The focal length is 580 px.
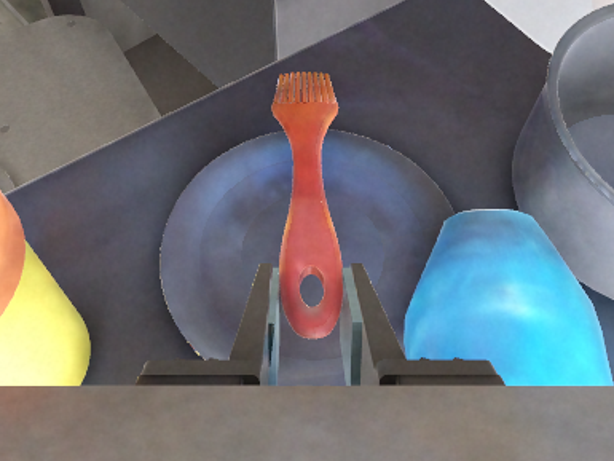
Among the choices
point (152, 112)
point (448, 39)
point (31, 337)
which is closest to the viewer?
point (31, 337)

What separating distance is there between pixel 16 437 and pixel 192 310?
0.153 metres

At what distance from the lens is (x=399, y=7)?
1.239ft

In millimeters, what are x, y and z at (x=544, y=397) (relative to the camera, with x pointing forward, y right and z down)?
(119, 48, 34)

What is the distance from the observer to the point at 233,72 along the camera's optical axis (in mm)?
586

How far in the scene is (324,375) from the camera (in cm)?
24.5

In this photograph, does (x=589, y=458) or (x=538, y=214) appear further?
(x=538, y=214)

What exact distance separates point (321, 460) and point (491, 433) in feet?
0.107

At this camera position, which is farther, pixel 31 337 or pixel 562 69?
pixel 562 69

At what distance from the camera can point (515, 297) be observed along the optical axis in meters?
0.225

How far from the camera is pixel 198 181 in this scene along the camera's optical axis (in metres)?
0.294

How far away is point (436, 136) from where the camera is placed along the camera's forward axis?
323mm

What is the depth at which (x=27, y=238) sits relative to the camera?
28.8 centimetres

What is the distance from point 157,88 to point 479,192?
3.180ft

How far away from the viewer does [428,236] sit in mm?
281

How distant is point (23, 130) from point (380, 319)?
67.5 cm

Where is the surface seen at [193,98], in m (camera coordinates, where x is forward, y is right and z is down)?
(1.139, -0.225, -0.262)
